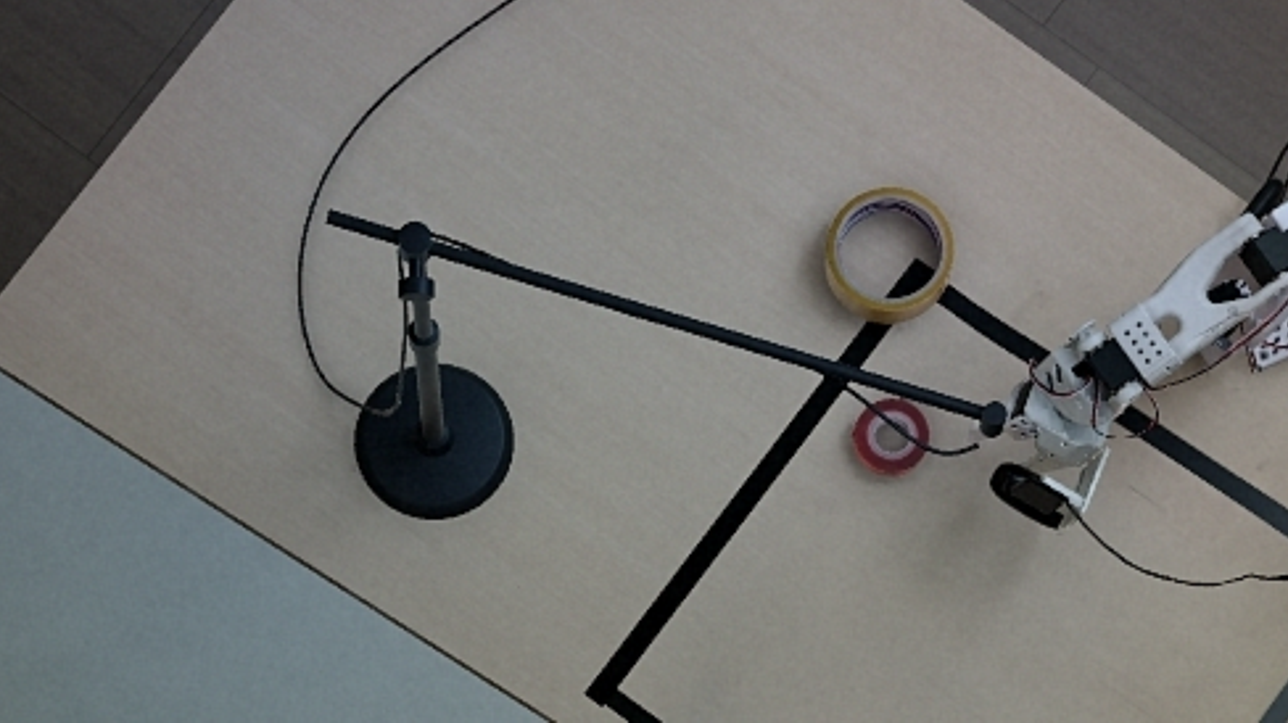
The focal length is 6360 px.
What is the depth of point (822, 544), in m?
4.734
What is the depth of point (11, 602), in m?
4.734
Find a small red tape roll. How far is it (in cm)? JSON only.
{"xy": [893, 465], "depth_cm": 473.0}
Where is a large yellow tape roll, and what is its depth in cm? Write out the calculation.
Pixel: (890, 196)
Edge pixels: (890, 188), (890, 324)
Size in pixels = 324 − 188 = 136 px
Physical size ≈ 10.2 cm
Distance from the camera = focal length × physical size / size in pixels = 6360 × 10.2 / 136 = 477.0 cm
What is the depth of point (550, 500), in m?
4.745
